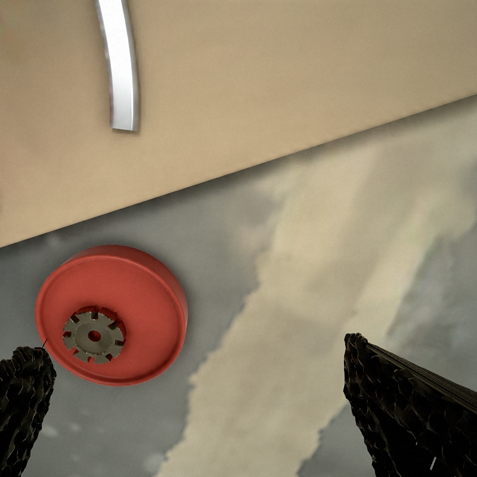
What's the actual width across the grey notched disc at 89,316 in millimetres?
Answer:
37 mm
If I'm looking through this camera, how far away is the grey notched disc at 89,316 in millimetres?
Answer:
178 mm
